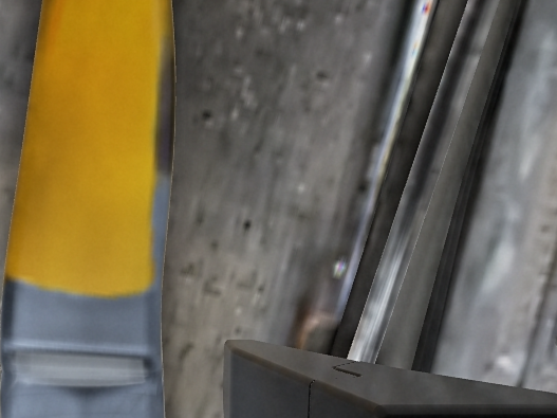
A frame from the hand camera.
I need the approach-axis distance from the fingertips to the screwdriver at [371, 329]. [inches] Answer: 0.4 inches ahead.
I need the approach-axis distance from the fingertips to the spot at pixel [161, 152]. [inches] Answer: 0.2 inches ahead.
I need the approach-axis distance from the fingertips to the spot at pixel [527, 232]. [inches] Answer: 0.5 inches ahead.
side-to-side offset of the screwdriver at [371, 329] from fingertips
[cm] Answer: Approximately 4.3 centimetres to the right.
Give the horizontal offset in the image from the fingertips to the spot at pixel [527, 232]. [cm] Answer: 6.6 centimetres to the right, approximately.
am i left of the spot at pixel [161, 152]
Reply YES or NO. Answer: YES.
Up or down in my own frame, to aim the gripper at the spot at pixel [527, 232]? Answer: You'd move up.
